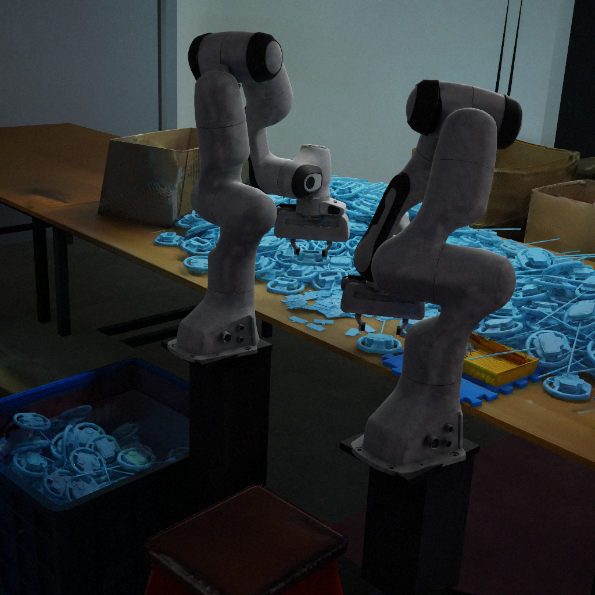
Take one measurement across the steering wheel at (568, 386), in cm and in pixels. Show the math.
Actual span: about 10.0 cm
Opposite edges: (543, 381), (590, 391)
Apparent span = sqrt((590 - 543)^2 + (391 - 381)^2) = 48 px
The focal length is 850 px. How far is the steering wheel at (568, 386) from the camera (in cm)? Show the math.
Distance = focal length * actual span / apparent span = 850 * 10.0 / 48 = 177.1 cm
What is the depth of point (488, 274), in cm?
144.3
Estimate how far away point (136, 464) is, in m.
2.38
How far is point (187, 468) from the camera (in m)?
2.25
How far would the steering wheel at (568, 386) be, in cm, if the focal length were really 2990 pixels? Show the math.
Distance = focal length * actual span / apparent span = 2990 * 10.0 / 48 = 622.9 cm
